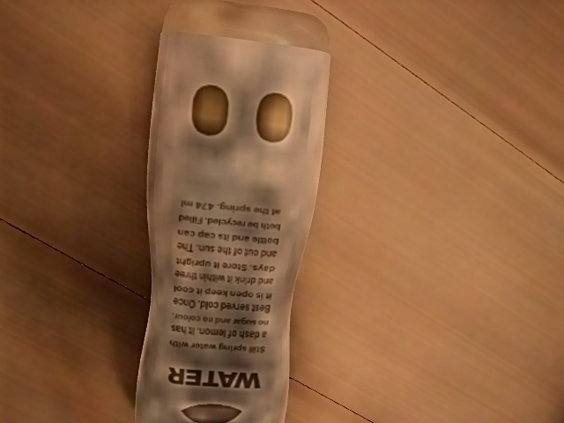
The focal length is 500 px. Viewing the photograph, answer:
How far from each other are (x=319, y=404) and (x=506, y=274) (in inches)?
4.29

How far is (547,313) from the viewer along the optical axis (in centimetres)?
24.1

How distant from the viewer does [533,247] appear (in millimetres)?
232

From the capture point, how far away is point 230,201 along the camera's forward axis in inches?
6.21

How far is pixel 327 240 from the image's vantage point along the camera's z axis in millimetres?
223

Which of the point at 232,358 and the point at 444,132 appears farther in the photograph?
the point at 444,132

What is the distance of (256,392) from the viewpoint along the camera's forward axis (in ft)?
0.573

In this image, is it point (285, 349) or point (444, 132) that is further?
point (444, 132)

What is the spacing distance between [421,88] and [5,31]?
0.169 metres

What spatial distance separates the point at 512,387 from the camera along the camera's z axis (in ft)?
0.816

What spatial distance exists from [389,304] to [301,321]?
4.2cm

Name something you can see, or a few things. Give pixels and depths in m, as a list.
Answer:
- white bottle (212, 167): 0.155 m

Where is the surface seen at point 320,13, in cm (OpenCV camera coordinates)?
(1.6, -8.0, 20.1)

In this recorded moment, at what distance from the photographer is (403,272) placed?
0.230 metres

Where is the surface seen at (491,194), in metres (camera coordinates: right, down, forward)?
(0.095, -0.008, 0.225)

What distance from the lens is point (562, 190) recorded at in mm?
227

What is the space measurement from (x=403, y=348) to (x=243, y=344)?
101mm

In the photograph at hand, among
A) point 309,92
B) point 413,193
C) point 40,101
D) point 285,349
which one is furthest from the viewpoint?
point 413,193
